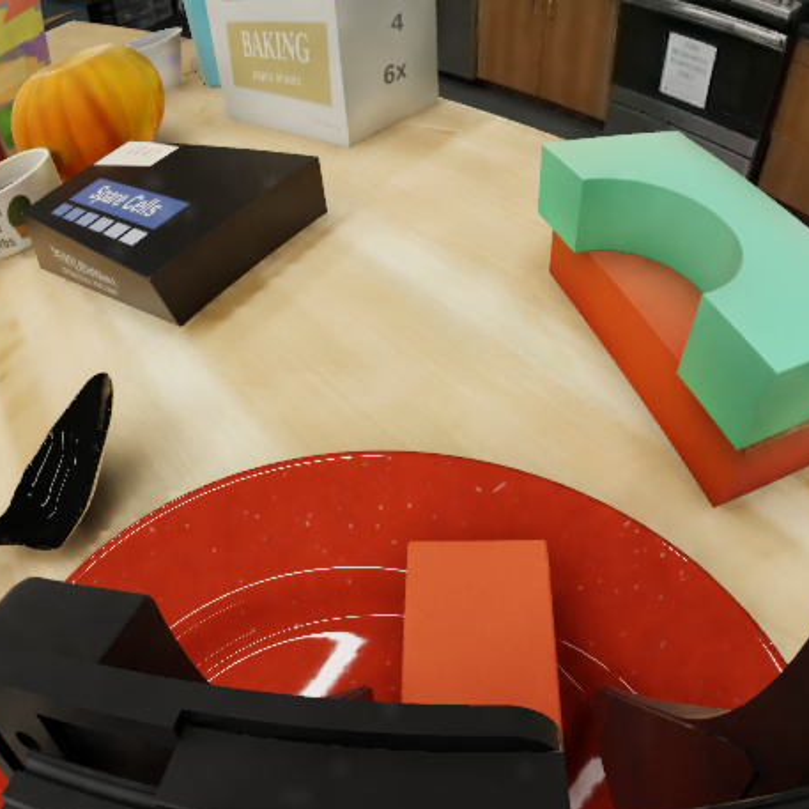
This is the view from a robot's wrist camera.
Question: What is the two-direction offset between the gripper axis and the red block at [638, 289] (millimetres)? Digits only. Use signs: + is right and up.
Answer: 62, 90

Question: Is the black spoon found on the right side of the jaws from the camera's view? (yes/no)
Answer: No.

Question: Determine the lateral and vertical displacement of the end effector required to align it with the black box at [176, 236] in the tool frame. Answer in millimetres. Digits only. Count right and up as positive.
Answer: -151, 116

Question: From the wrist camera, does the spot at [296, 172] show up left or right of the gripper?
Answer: left

